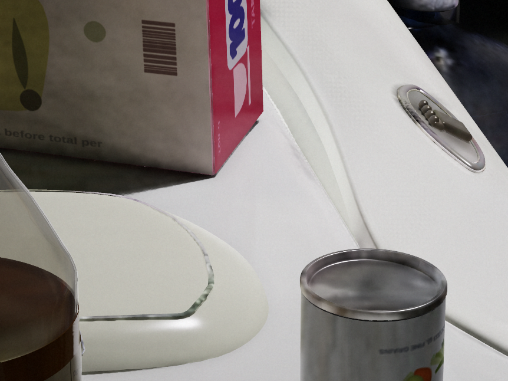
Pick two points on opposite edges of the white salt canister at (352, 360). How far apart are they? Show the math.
Actual size ≈ 4.0 cm
Endpoints: (299, 360), (443, 361)
Size in the image = sqrt((443 - 299)^2 + (361 - 360)^2) = 144 px
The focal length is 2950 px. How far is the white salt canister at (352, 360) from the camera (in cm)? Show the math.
Distance from the camera = focal length * actual size / size in the image = 2950 * 4.0 / 144 = 81.9 cm
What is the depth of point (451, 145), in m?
1.273
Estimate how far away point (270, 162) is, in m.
1.113
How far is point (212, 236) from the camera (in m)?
1.035
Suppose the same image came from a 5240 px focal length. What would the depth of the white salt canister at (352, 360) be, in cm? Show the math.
Distance from the camera = focal length * actual size / size in the image = 5240 * 4.0 / 144 = 145.6 cm
